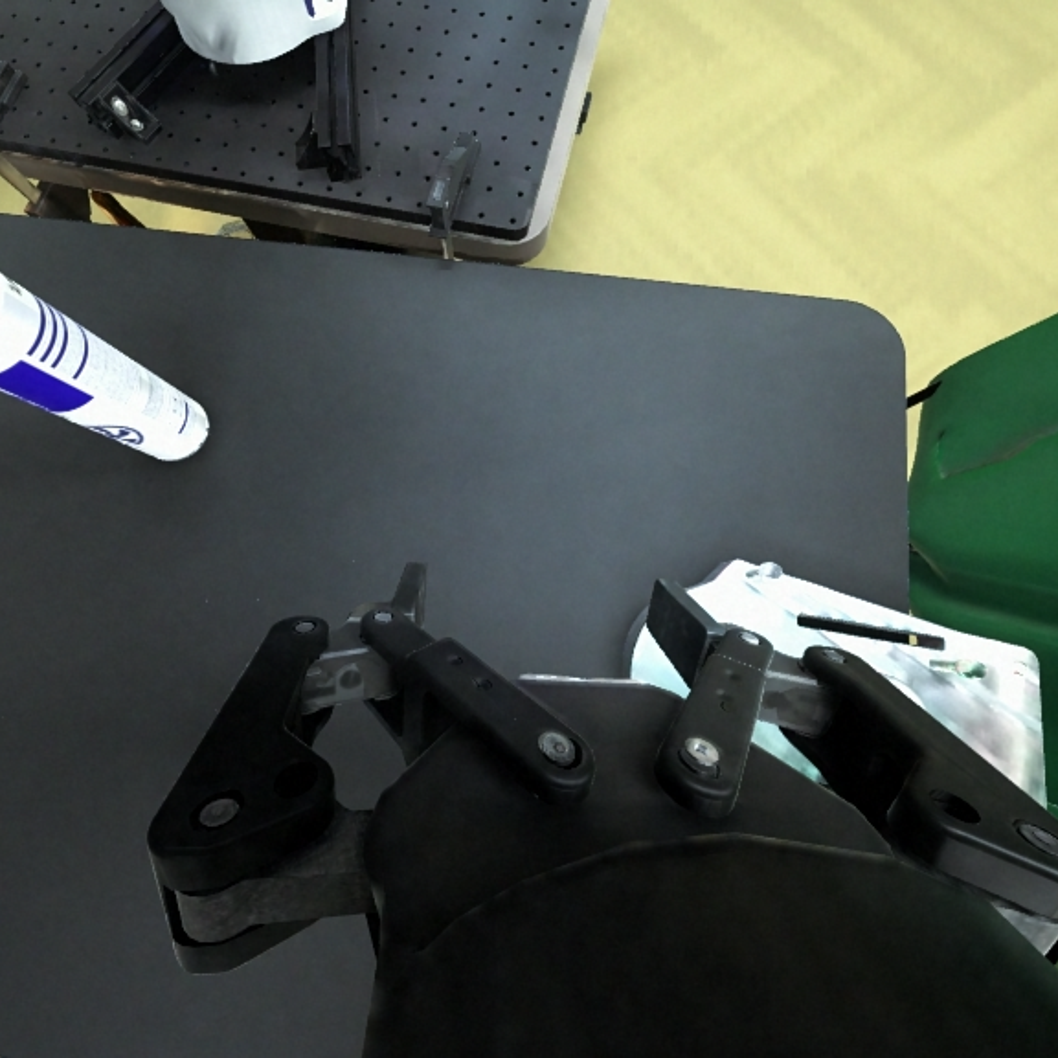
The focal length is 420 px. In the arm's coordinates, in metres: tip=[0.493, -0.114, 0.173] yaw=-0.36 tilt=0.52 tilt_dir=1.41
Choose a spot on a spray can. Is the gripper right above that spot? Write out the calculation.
Spray can: at (2, 349)
Where the gripper would land: (519, 592)
Gap right in the picture ~ -0.292 m
Gap up in the picture ~ 0.110 m
Picture right, in the arm's axes = (cos(yaw), sin(yaw)) = (cos(-0.36), sin(-0.36)) = (0.936, -0.352)
Picture up, in the arm's axes = (-sin(yaw), cos(yaw)) = (0.352, 0.936)
Move = gap right * picture right + gap up * picture up = -0.292 * (0.936, -0.352) + 0.110 * (0.352, 0.936) = (-0.235, 0.206) m
Goal = tip + move = (0.493, -0.114) + (-0.235, 0.206) = (0.258, 0.092) m
Distance to move = sqrt((-0.235)**2 + 0.206**2) = 0.313 m
Lined up (within 0.02 m)? 0.313 >= 0.02, so no
